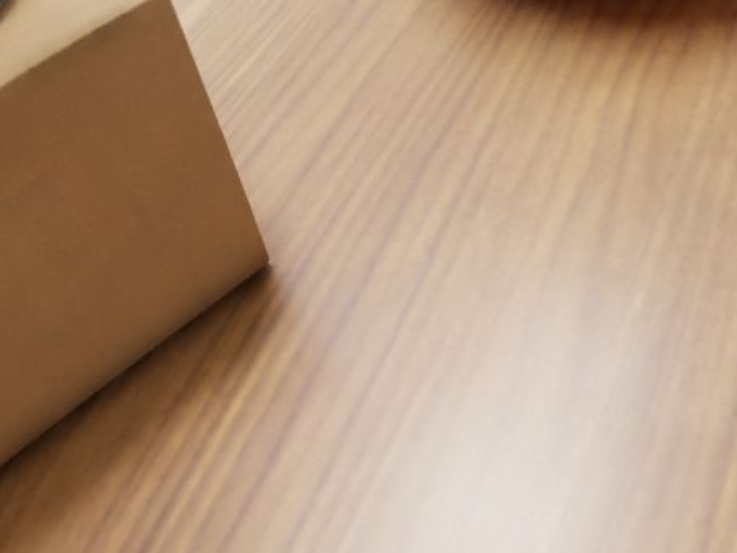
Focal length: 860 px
<question>From where the camera sits, does the spot at 394,112 lie nearer than the spot at 594,478? (yes/no)</question>
<answer>no</answer>
<question>What is the distance between the camera and the brown cardboard box @ 59,197?</question>
<answer>about 18 cm</answer>
<question>Guess how far the spot at 262,460 is from the lens.</question>
<answer>about 19 cm</answer>
<question>Depth to the spot at 77,483, please.</question>
<answer>about 20 cm</answer>
